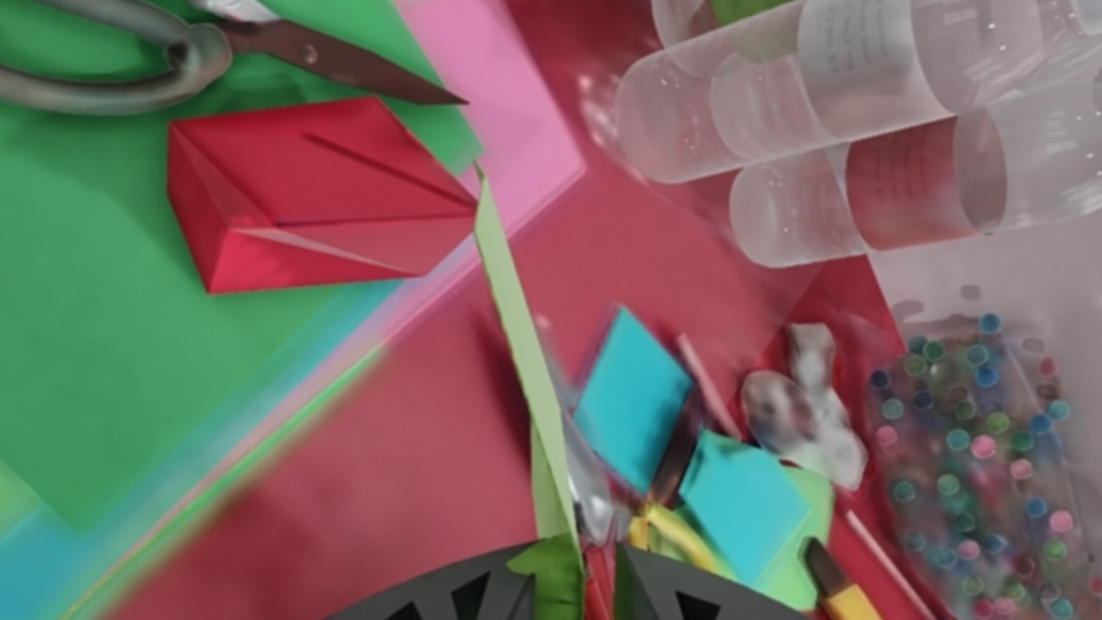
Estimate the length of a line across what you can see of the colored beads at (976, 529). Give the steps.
True span ≈ 12.5 cm
Endpoints: (906, 554), (1073, 496)
Apparent span = √((1073 - 906)² + (554 - 496)²) = 177 px
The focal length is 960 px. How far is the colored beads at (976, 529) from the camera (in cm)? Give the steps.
Depth = focal length × true span / apparent span = 960 × 12.5 / 177 = 67.8 cm
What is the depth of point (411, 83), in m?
0.364
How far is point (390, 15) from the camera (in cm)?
36.8
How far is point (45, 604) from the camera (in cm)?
27.7
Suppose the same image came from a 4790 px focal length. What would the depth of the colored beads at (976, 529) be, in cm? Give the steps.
Depth = focal length × true span / apparent span = 4790 × 12.5 / 177 = 338.3 cm
